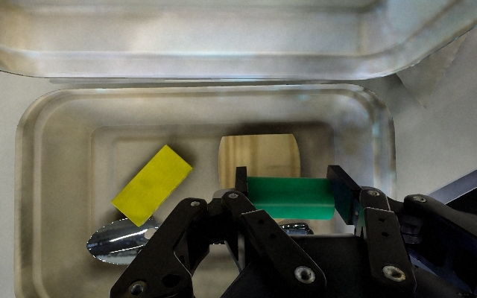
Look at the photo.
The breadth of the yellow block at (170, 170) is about 3 cm.
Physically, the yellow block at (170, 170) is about 6 cm in length.
